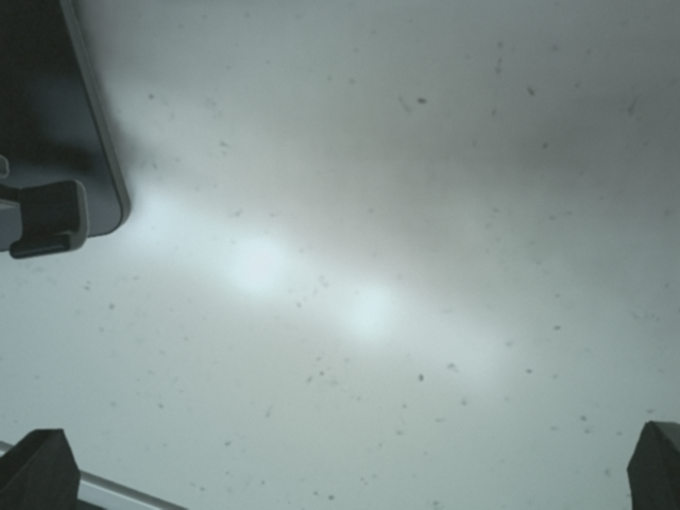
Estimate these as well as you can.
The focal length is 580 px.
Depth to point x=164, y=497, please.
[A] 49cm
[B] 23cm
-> [B]
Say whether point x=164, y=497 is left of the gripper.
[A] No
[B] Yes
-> [B]
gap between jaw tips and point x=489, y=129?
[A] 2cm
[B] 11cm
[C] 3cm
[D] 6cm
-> [B]
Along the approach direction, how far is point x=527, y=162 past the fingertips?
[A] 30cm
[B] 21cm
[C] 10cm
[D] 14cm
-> [C]
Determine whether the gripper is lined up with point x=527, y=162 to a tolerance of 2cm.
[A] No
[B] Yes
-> [A]
